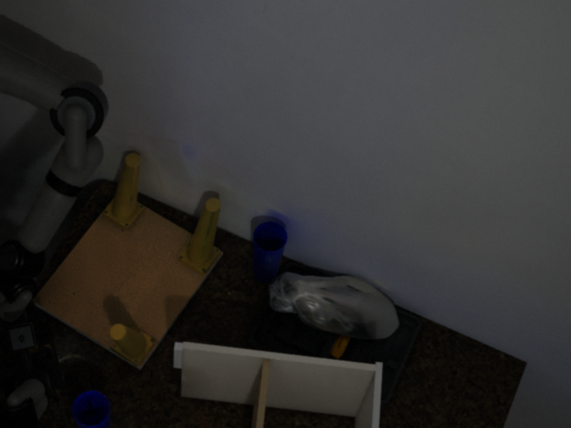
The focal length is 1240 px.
1. From where this photo was taken, how far away is the blue cup seen at <273, 245>?
roughly 2.40 meters
2. Which one is closer to the lens, the point at <88, 114> or the point at <84, 320>, in this image?
the point at <88, 114>
3. Depth reading at the point at <259, 426>?
roughly 2.05 meters
4. How far does the square tan board seen at <114, 296> lie from the point of view of this shot?
roughly 2.38 meters
